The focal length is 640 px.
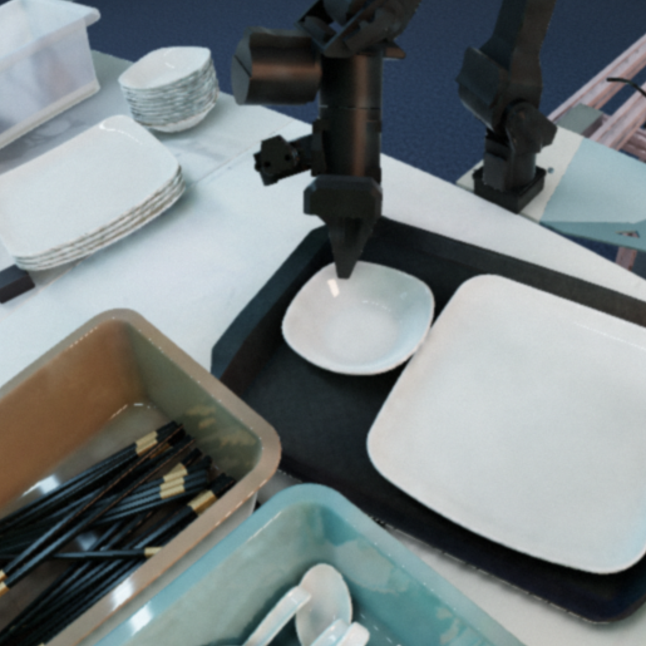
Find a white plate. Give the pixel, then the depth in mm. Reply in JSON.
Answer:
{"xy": [493, 400], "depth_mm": 514}

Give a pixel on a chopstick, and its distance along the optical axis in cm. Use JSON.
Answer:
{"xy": [34, 546], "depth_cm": 45.3}

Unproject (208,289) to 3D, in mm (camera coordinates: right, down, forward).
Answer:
(-119, -36, 661)

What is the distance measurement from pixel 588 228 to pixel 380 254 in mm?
234

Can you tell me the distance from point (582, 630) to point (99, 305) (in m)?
0.56

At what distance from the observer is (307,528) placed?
40.5 cm

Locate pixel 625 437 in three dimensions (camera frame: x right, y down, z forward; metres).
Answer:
(0.245, 0.090, 0.473)

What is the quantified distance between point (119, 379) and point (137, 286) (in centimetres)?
16.0

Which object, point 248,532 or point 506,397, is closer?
point 248,532

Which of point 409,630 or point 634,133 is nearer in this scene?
point 409,630

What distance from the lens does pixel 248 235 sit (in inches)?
28.00

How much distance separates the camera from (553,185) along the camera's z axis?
0.71 metres

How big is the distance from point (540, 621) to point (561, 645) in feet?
0.08

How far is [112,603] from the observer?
35.3 cm

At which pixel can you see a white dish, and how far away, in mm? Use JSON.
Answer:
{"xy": [386, 321], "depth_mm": 591}

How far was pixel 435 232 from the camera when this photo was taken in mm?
676

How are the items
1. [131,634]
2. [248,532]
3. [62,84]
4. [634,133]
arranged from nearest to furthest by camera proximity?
1. [131,634]
2. [248,532]
3. [634,133]
4. [62,84]

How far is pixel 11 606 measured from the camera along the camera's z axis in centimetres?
44.1

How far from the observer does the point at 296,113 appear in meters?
2.33

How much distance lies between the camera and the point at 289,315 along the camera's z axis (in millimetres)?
575
